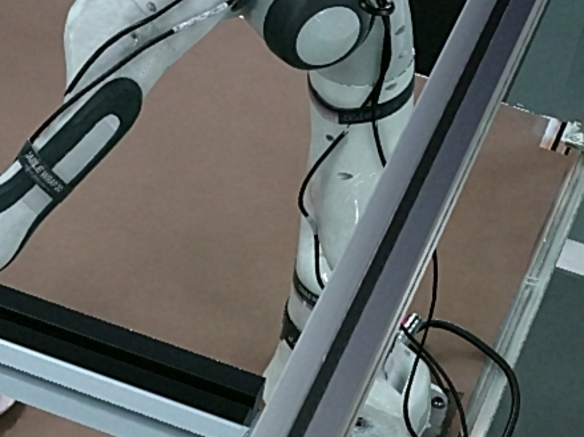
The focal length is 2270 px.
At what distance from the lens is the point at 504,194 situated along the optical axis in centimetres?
310.1

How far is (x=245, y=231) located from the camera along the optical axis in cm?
296.9

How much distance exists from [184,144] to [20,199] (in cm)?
93.3

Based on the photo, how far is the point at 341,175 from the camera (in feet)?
7.94

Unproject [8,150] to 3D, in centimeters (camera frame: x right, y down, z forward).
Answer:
(-37.8, -9.1, 301.9)

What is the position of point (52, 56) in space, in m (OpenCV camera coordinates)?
(-0.336, -0.228, 3.181)

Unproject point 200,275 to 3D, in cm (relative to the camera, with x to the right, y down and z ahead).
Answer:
(-11.7, 7.3, 289.4)

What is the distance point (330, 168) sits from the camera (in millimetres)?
2423

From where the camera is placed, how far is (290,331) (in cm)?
263.3

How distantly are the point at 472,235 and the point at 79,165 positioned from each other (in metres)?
0.96

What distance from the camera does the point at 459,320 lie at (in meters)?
2.90

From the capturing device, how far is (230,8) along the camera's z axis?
2250 millimetres

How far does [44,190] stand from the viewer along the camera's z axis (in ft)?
7.10

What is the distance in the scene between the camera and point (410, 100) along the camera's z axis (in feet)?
7.89

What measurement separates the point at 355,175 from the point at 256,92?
794mm

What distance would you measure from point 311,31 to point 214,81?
1.00 meters
